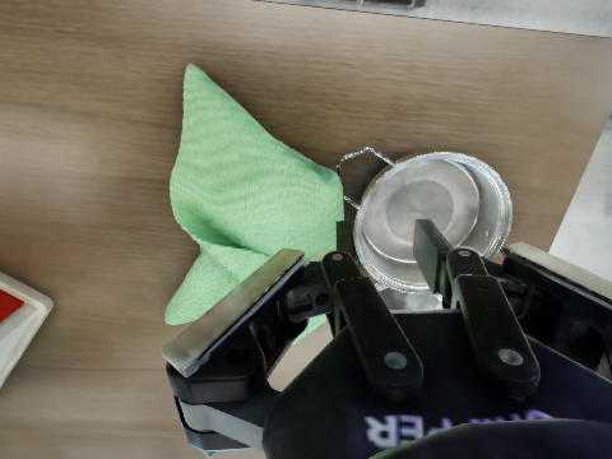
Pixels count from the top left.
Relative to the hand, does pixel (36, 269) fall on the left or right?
Left.
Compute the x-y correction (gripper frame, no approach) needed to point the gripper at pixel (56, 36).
182mm to the left, 98mm up.
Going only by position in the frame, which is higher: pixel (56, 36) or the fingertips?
Pixel (56, 36).
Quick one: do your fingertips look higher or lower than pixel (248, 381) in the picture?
Higher.
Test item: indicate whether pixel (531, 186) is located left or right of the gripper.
Right.
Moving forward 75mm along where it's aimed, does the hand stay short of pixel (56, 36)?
No.
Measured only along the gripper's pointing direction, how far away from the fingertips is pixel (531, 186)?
64mm.
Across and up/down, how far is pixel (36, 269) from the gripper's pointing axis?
252mm to the left, 58mm down.
